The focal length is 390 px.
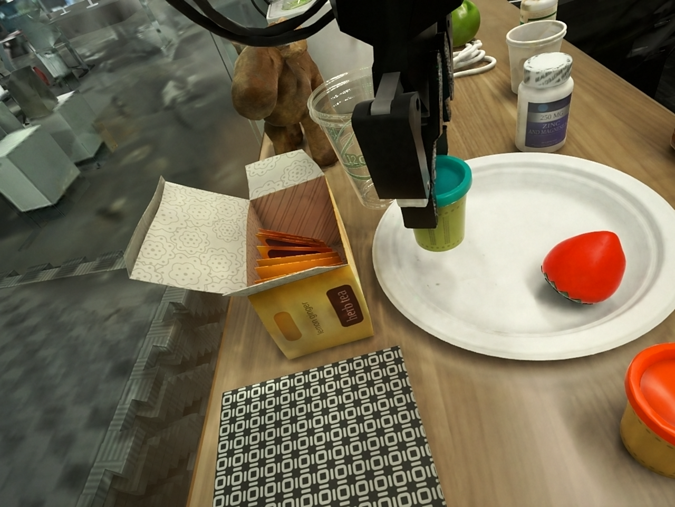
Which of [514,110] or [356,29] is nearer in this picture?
[356,29]

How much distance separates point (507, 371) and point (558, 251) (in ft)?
0.282

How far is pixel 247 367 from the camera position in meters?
0.310

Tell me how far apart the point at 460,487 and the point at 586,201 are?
25.1cm

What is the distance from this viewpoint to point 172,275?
0.241 meters

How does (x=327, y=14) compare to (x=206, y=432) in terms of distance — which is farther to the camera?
(x=206, y=432)

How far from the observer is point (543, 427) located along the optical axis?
22.7 cm

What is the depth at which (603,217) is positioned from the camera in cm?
31.8

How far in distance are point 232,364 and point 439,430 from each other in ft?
0.542

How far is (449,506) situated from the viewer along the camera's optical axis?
8.36 inches

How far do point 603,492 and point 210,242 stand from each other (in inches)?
10.60

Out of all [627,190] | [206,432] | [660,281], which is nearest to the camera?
[660,281]

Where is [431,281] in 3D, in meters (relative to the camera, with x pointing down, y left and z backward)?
(0.023, -0.076, -0.319)

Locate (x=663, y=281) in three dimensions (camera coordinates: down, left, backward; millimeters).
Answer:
(17, -203, -246)

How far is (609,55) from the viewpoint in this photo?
97.2 centimetres

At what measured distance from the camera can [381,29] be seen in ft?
0.575

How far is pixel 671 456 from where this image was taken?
0.587ft
